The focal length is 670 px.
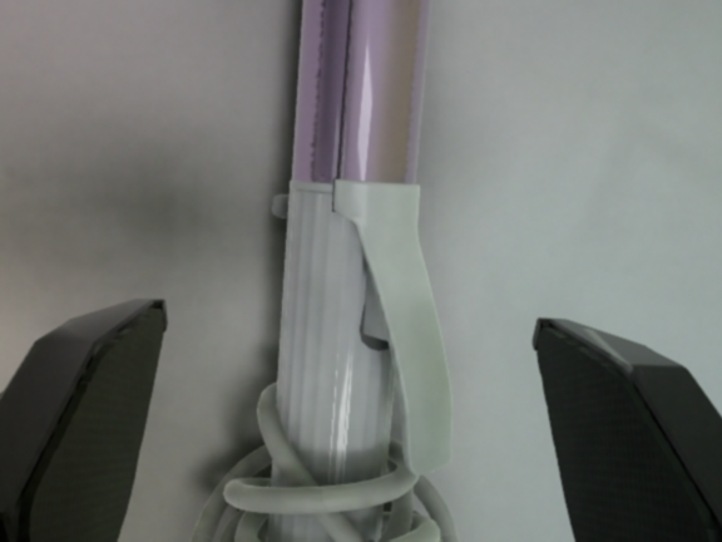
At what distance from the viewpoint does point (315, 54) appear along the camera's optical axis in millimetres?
144

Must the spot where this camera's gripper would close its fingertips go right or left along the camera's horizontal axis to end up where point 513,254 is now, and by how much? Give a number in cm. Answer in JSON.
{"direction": "right", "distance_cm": 4.5}

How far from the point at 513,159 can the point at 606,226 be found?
3.6 cm

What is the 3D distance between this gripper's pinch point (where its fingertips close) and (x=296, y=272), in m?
0.04

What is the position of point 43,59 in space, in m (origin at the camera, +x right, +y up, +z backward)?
(-0.076, 0.050, -0.155)

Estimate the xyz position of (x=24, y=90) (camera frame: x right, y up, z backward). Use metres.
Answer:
(-0.080, 0.043, -0.155)

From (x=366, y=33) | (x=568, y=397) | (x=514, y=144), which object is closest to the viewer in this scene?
(x=568, y=397)

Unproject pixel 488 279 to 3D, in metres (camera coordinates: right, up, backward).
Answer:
(0.036, -0.002, -0.193)

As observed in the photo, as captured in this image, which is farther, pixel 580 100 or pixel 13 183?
pixel 580 100

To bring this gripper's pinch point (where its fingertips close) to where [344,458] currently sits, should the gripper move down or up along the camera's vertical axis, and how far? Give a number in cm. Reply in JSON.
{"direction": "down", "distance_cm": 3.3}

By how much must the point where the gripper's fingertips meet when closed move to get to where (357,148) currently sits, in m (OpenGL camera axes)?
(0.001, 0.035, -0.030)

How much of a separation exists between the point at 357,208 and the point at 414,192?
16 mm

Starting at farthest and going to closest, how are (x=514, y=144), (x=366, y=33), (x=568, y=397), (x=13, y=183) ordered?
1. (x=514, y=144)
2. (x=13, y=183)
3. (x=366, y=33)
4. (x=568, y=397)

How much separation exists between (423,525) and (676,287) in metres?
0.11

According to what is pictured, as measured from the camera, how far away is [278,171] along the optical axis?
173 mm

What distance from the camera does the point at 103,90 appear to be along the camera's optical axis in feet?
0.52

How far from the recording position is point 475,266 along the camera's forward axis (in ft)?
0.63

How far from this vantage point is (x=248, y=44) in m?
0.17

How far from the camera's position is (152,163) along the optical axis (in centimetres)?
16.5

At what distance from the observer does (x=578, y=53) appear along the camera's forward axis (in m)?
0.19

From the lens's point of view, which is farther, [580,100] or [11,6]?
[580,100]

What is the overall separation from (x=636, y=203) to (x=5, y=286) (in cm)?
17.4

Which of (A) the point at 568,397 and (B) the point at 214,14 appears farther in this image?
(B) the point at 214,14

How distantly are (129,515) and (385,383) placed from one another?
0.09 m

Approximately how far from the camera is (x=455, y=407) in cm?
19.9

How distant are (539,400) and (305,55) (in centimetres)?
12.3

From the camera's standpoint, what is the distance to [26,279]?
163 mm
